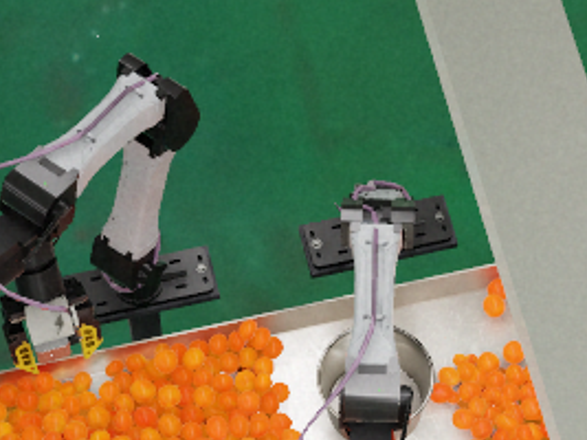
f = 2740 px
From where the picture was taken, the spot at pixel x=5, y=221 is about 3.32m away.
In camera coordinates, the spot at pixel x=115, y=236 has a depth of 3.62m.
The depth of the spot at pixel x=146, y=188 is 3.55m.
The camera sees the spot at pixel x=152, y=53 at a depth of 4.96m.
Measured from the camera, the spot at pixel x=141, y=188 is 3.55m away.
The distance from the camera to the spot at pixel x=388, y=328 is 3.31m.
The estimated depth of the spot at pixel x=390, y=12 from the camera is 5.01m.
